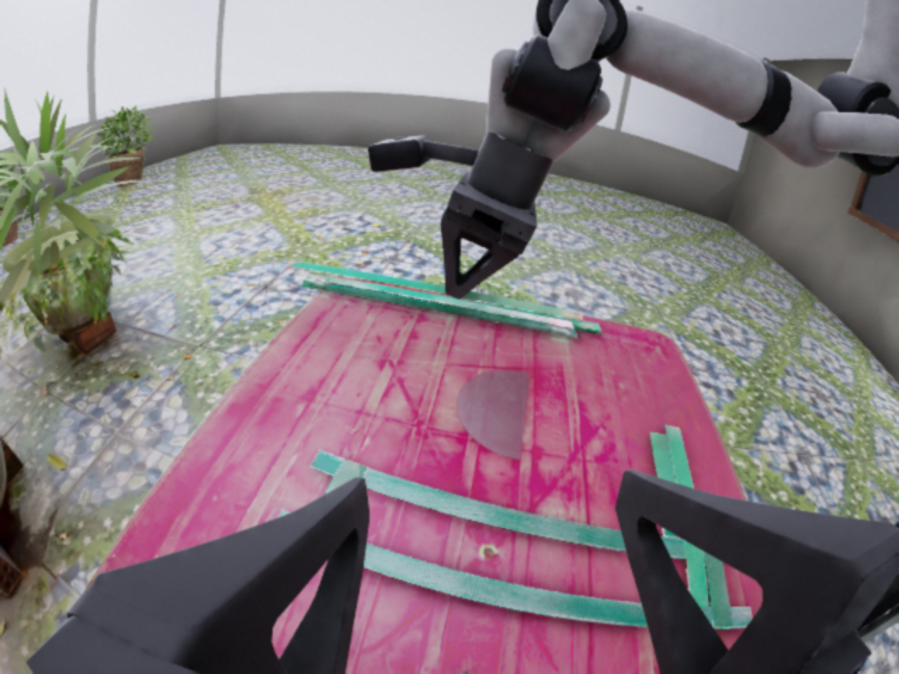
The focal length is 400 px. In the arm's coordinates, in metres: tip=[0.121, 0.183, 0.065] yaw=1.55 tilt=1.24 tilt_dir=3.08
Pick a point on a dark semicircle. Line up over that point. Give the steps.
Dark semicircle: pixel (482, 406)
Spot straight below the gripper: (447, 617)
Offset right in the picture ≈ 0.026 m
Offset up in the picture ≈ 0.162 m
Picture right, in the arm's axes = (cos(yaw), sin(yaw)) = (cos(1.55), sin(1.55)) = (0.021, 1.000)
Picture up, in the arm's axes = (-sin(yaw), cos(yaw)) = (-1.000, 0.021)
Move = offset right × picture right + offset up × picture up = 0.026 × (0.021, 1.000) + 0.162 × (-1.000, 0.021) = (-0.161, 0.029) m
Goal = tip + move = (0.121, 0.183) + (-0.161, 0.029) = (-0.040, 0.212) m
Distance to move = √((-0.161)² + 0.029²) = 0.164 m
Lined up to begin with (within 0.02 m)? 0.164 ≥ 0.02, so no
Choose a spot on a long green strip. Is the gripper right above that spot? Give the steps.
Long green strip: pixel (367, 275)
Spot straight below the gripper: (447, 617)
Offset right in the picture ≈ -0.084 m
Offset up in the picture ≈ 0.281 m
Picture right, in the arm's axes = (cos(yaw), sin(yaw)) = (cos(1.55), sin(1.55)) = (0.021, 1.000)
Picture up, in the arm's axes = (-sin(yaw), cos(yaw)) = (-1.000, 0.021)
Move = offset right × picture right + offset up × picture up = -0.084 × (0.021, 1.000) + 0.281 × (-1.000, 0.021) = (-0.283, -0.078) m
Goal = tip + move = (0.121, 0.183) + (-0.283, -0.078) = (-0.162, 0.105) m
Distance to move = √((-0.283)² + (-0.078)²) = 0.294 m
Lined up (within 0.02 m)? 0.294 ≥ 0.02, so no
